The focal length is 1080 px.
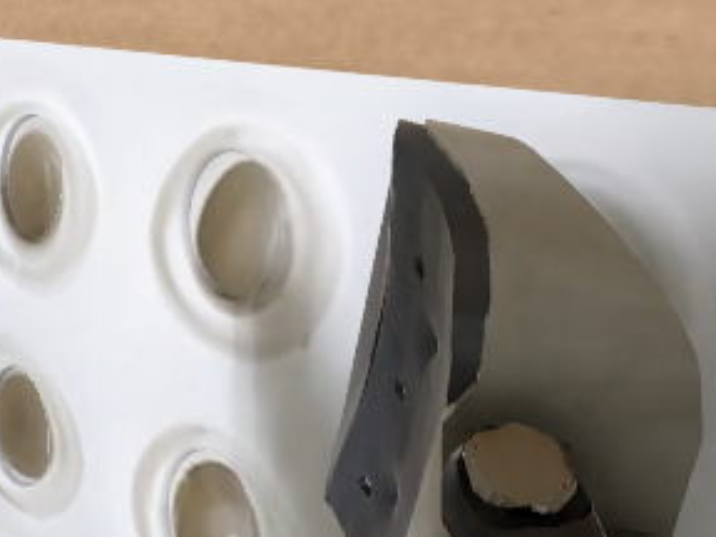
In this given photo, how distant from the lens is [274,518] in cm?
18.8

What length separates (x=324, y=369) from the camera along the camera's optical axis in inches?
7.01

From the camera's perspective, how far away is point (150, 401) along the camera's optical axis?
0.667ft

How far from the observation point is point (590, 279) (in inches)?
3.45

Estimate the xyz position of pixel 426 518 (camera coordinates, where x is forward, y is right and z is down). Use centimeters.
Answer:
(9.0, 0.5, 2.0)

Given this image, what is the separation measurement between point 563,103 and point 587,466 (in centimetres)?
7.0

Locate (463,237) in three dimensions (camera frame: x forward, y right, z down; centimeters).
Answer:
(8.9, 0.8, -0.3)

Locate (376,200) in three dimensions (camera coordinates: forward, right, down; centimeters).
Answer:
(16.7, 0.3, -1.1)

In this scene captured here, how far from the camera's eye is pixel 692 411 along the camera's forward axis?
0.087 m

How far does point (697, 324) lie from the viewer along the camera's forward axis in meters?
0.141

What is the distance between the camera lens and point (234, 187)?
0.187m

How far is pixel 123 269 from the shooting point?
8.00 inches

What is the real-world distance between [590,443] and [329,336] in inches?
3.58

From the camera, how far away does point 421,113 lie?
16.1 cm

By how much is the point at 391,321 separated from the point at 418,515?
0.074ft

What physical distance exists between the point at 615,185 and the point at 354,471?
2.01 inches
